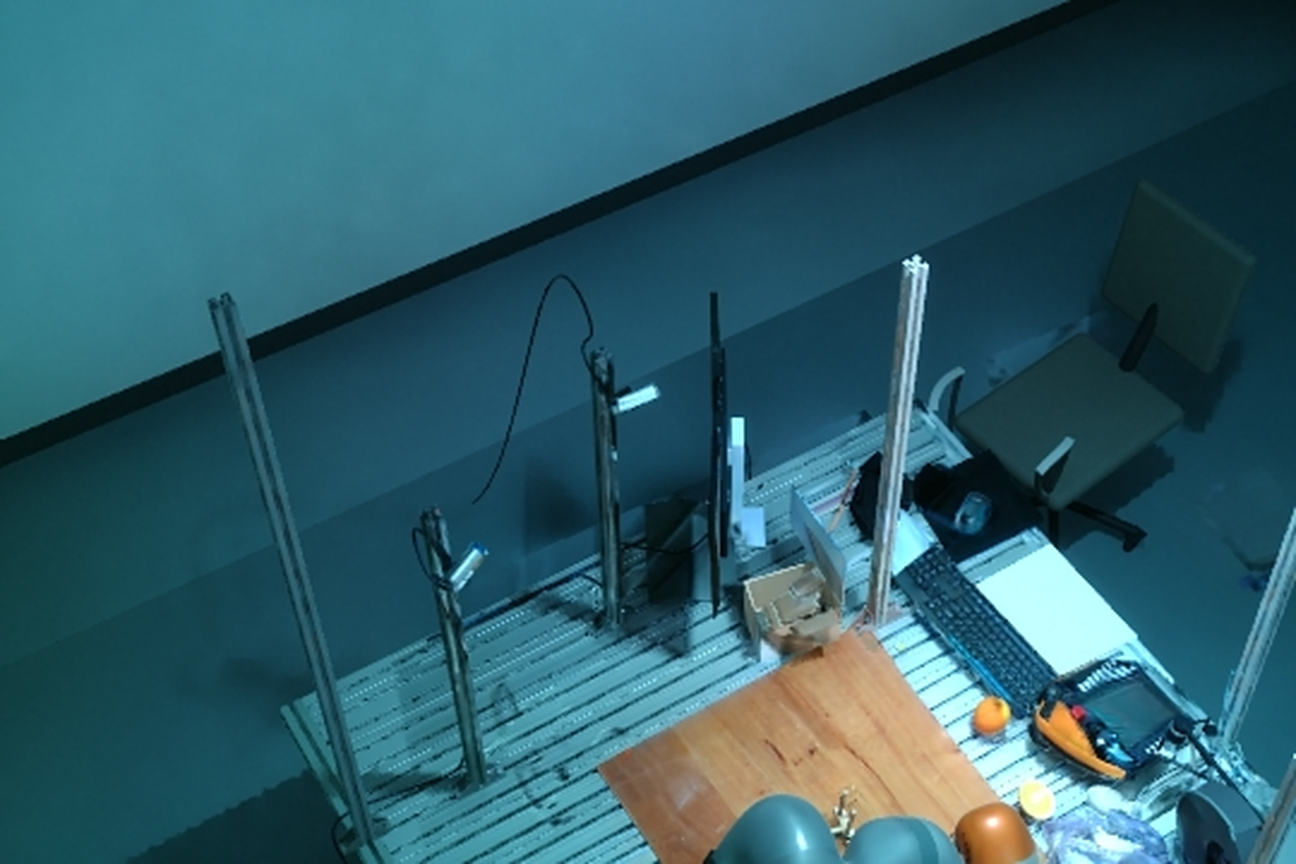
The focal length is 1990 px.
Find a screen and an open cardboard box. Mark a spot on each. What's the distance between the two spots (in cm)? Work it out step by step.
Screen: at (694, 579), depth ≈ 398.7 cm
Open cardboard box: at (774, 613), depth ≈ 381.5 cm
Offset across the image ≈ 16.6 cm
Depth offset = 398.7 − 381.5 = 17.2 cm
Total distance = √(offset across the image² + depth offset²) = √(16.6² + 17.2²) = 23.9 cm
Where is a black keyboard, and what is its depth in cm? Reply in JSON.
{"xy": [927, 579], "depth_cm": 399.1}
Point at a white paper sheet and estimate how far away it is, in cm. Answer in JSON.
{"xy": [1042, 601], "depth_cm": 398.6}
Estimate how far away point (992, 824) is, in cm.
307.3
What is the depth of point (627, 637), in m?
3.924
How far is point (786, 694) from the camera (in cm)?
382.8
